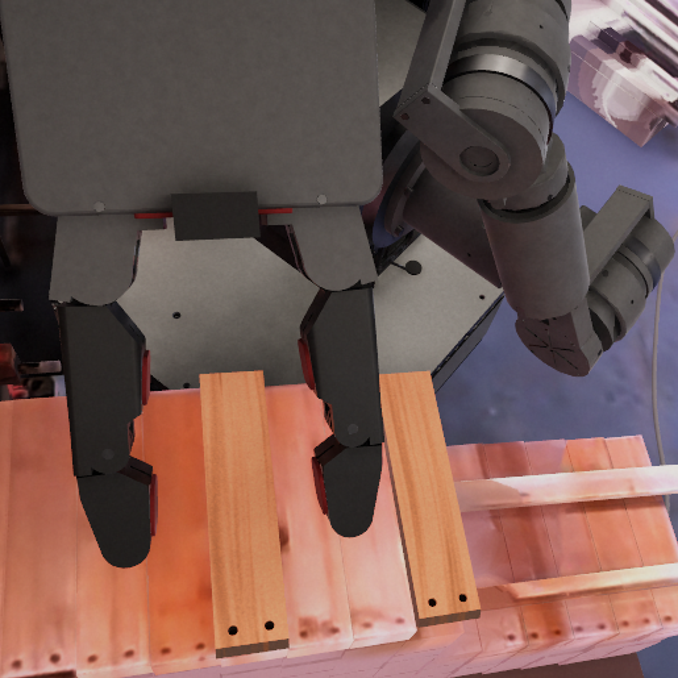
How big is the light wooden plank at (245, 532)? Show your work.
Physical span ~ 18.3 cm
Edge pixels: (236, 372), (252, 654)
Span in pixels = sqrt((252 - 236)**2 + (654 - 372)**2) = 282 px
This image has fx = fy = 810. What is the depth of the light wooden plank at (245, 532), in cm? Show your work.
Depth = focal length * physical span / span in pixels = 810 * 18.3 / 282 = 52.6 cm
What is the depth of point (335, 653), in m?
0.544
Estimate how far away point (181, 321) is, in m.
1.219
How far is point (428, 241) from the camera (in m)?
1.383
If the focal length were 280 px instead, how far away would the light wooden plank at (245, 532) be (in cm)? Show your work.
Depth = focal length * physical span / span in pixels = 280 * 18.3 / 282 = 18.2 cm
